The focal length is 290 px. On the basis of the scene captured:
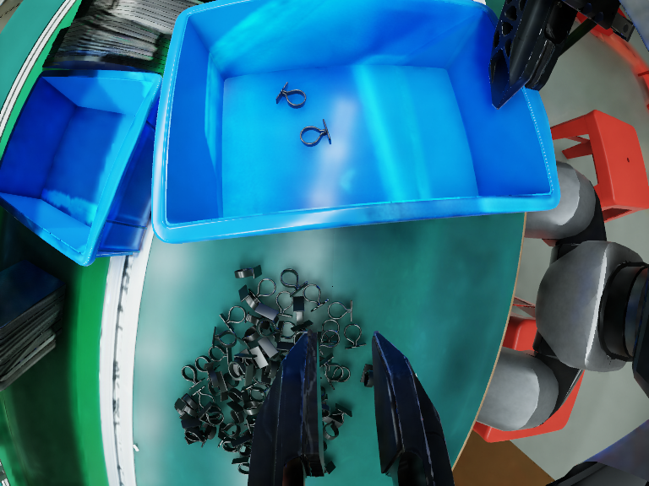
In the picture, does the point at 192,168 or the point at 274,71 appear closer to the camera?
the point at 192,168

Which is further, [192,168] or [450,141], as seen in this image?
[450,141]

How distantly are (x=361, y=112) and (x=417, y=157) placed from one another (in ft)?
0.151

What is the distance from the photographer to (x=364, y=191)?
0.555 feet

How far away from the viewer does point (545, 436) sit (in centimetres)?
87.2

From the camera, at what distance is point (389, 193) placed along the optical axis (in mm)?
170

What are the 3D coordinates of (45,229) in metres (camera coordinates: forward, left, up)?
(0.140, 0.198, 0.010)

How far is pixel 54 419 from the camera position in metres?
0.190

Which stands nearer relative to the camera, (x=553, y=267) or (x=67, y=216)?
(x=67, y=216)

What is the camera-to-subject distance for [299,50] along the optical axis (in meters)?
0.157

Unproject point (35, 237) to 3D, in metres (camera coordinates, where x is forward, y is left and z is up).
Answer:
(0.204, 0.310, 0.006)

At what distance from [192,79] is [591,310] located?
352mm

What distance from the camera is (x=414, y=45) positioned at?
0.510 feet

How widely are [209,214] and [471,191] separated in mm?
159

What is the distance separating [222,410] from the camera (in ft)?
0.636

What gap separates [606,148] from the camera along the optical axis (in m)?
0.513

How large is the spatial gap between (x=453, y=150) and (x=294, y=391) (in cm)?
17.0
